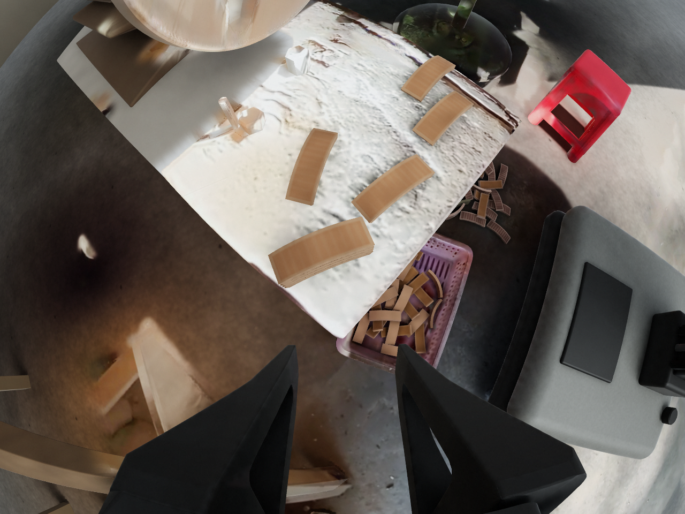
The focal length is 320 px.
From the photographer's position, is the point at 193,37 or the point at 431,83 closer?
the point at 193,37

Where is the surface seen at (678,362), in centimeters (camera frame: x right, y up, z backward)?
(62.4, -19.6, -33.8)

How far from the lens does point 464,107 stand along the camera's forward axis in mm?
244

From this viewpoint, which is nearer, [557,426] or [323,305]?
[323,305]

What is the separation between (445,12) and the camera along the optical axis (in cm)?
83.6

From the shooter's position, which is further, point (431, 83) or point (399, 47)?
point (399, 47)

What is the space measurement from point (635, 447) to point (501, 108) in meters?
0.75

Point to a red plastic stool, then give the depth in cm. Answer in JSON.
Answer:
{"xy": [591, 76], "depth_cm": 54.2}

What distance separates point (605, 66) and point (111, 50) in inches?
42.85

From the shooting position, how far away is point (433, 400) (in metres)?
0.07

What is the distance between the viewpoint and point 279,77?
0.27 m

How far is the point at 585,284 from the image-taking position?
1.571 feet

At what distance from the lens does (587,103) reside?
582 mm

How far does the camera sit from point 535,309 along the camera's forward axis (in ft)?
1.87

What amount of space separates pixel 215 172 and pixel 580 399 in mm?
665

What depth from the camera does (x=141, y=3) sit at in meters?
0.11

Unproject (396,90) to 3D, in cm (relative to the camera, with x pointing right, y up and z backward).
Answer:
(4.9, 15.2, -26.4)

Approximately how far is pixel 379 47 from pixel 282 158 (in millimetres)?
160
